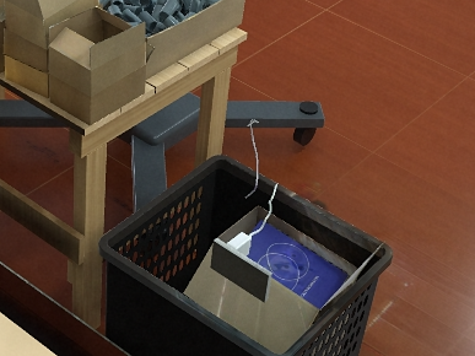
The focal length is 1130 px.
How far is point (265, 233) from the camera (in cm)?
269.7
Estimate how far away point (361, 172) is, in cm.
333.9
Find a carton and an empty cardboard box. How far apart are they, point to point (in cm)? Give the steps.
Carton: pixel (104, 102), depth ≈ 233.8 cm
Empty cardboard box: pixel (109, 47), depth ≈ 226.6 cm
Difference across the image ≈ 11.2 cm
Depth difference = 233.8 - 226.6 = 7.2 cm
Distance = √(difference across the image² + depth difference²) = √(11.2² + 7.2²) = 13.3 cm
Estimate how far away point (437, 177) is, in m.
3.35
